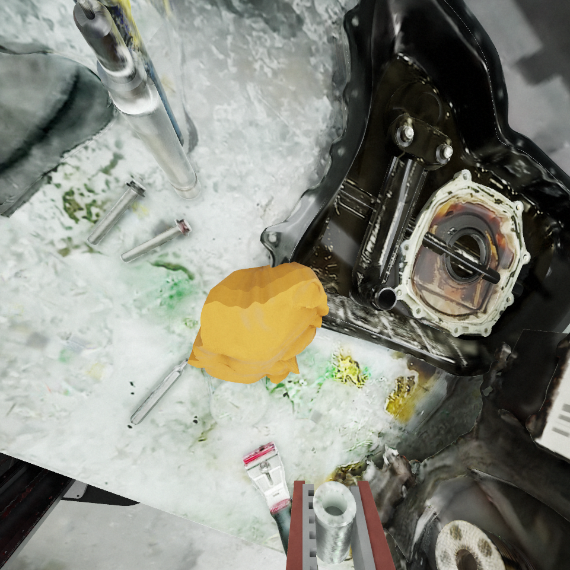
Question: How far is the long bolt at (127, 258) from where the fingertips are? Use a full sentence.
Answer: The long bolt at (127, 258) is located 239 mm from the end effector's fingertips.

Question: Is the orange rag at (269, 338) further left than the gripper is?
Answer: Yes.

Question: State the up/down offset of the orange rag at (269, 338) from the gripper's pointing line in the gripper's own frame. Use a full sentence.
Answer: In the tool frame, the orange rag at (269, 338)'s up/down displacement from the approach line is 23 mm up.

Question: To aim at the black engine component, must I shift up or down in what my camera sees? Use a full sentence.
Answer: To face the black engine component head-on, the arm should shift in its camera frame up.

